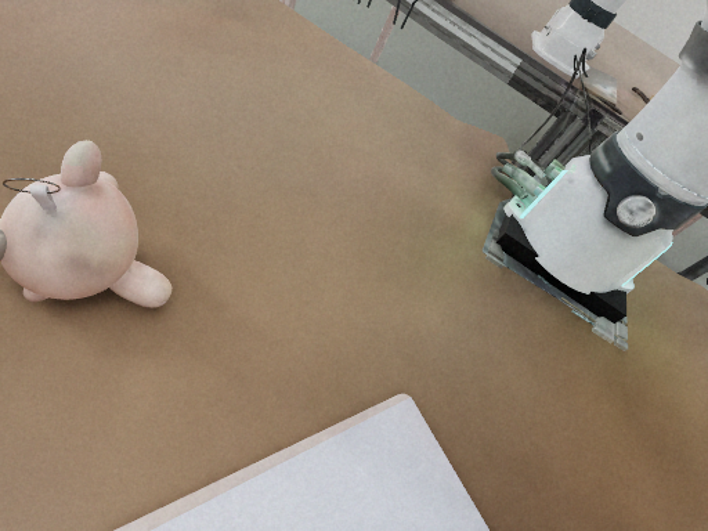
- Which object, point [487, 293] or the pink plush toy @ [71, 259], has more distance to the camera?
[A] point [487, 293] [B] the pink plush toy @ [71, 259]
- A
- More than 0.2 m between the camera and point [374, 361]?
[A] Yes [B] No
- A
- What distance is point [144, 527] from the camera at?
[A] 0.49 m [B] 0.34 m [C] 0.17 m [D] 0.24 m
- D
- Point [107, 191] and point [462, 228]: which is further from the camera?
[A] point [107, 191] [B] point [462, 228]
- B
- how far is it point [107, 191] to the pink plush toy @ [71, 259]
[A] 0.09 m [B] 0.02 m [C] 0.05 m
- C
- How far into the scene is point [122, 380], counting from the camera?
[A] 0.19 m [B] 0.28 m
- B
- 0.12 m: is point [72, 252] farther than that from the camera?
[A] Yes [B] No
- A
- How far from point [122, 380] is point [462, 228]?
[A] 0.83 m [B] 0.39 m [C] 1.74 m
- B
